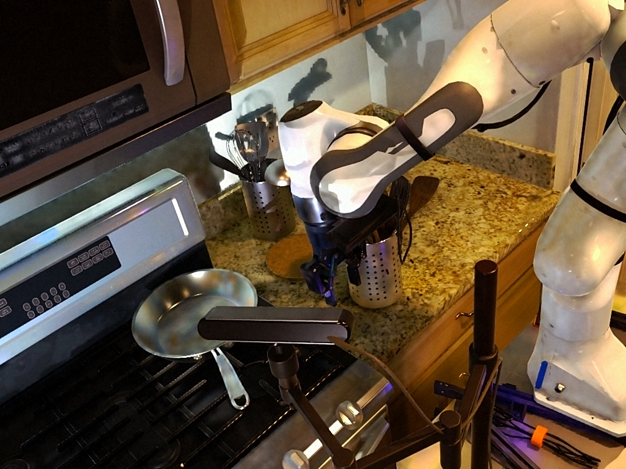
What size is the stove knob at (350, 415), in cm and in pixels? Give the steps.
Physical size ≈ 5.0 cm
Endpoints: (338, 406), (361, 423)
Size in the image = √((361 - 338)² + (423 - 406)²) = 29 px
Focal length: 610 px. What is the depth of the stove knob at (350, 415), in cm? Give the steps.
Distance from the camera = focal length · physical size / size in the image = 610 · 5.0 / 29 = 105.2 cm
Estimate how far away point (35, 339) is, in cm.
121.6
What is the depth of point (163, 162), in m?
1.485
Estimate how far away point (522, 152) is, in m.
1.595
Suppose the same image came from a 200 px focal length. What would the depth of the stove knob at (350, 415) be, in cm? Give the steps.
Distance from the camera = focal length · physical size / size in the image = 200 · 5.0 / 29 = 34.5 cm
